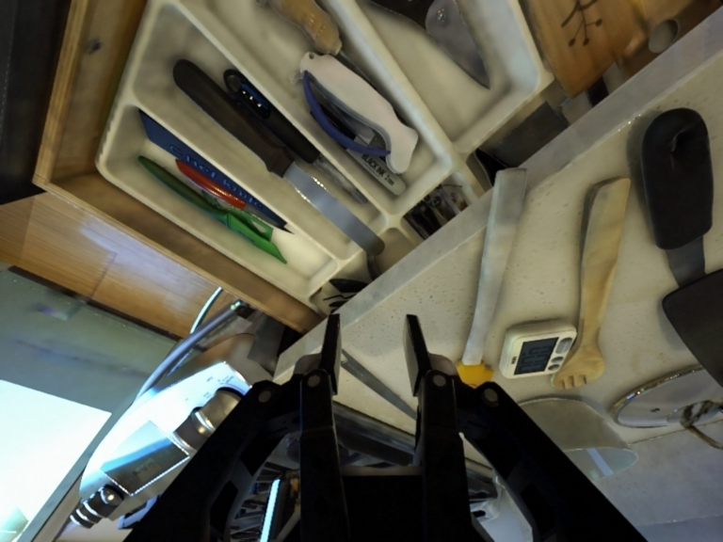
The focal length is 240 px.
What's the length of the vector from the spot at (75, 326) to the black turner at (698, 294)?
84.1 in or so.

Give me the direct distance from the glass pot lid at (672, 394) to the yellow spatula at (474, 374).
11.2 in or so.

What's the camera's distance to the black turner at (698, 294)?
The depth is 8.6 in.

